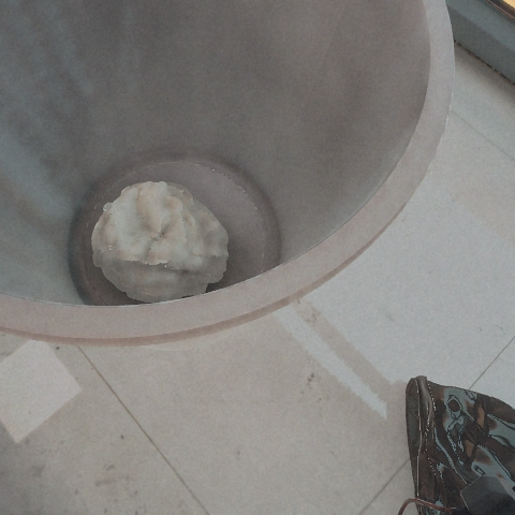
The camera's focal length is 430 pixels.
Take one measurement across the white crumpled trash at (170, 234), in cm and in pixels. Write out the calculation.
True size ≈ 8.9 cm
Edge pixels: (113, 283), (204, 206)
Apparent size = √((204 − 113)² + (283 − 206)²) = 119 px
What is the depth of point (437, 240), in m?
0.734
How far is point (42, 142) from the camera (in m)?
0.299
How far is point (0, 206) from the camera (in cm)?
25.7
